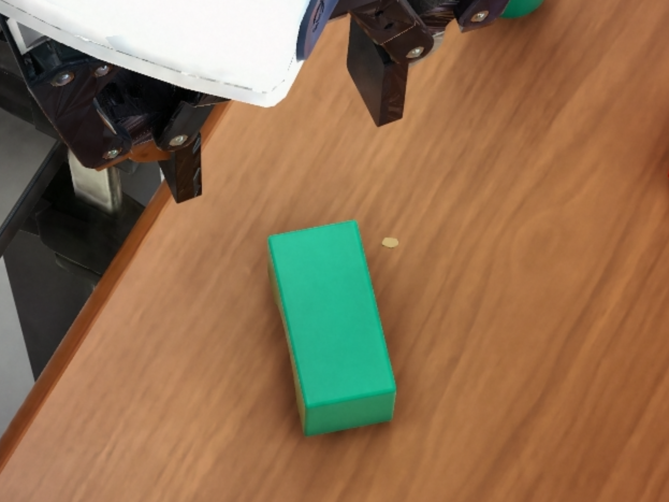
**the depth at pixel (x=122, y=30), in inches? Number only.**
19.2

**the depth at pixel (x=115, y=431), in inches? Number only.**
32.0

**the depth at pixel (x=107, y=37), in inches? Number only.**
19.3

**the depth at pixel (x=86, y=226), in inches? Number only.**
35.4

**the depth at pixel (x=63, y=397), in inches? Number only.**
32.1

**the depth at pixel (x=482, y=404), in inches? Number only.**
32.2

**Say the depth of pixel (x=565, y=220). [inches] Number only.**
33.3

